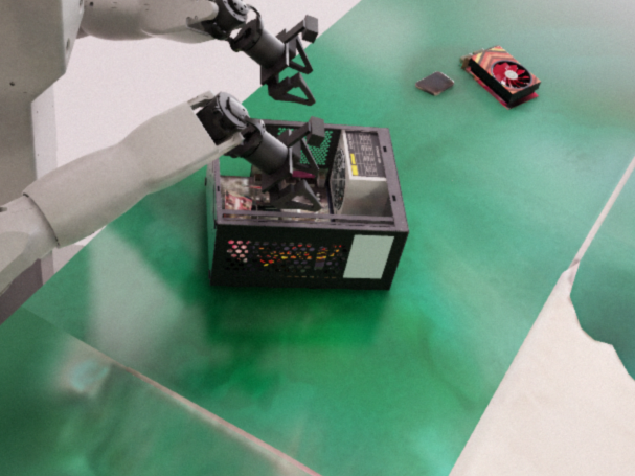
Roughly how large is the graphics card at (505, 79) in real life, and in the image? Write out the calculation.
Real size: about 18.8 cm
Opposite edges: (474, 51), (529, 100)
Apparent size = sqrt((529 - 474)^2 + (100 - 51)^2) = 74 px
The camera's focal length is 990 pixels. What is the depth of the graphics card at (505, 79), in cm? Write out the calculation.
Depth = focal length * real size / apparent size = 990 * 18.8 / 74 = 251.5 cm
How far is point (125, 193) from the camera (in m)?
1.439
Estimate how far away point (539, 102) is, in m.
2.384
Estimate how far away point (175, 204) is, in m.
1.931
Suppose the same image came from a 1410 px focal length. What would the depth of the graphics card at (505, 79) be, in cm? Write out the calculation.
Depth = focal length * real size / apparent size = 1410 * 18.8 / 74 = 358.2 cm
